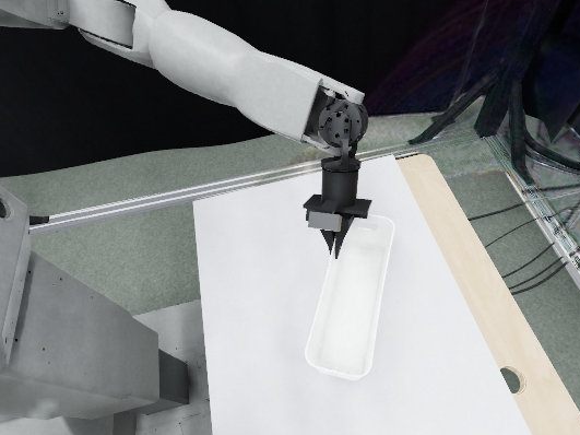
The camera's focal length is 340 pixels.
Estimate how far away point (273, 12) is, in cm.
132.0
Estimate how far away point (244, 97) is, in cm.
49.4
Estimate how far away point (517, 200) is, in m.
1.478
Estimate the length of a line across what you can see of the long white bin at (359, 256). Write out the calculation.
Physical size ≈ 9.8 cm
Edges: (322, 290), (381, 300)
Size in pixels = √((381 − 322)² + (300 − 290)²) = 60 px
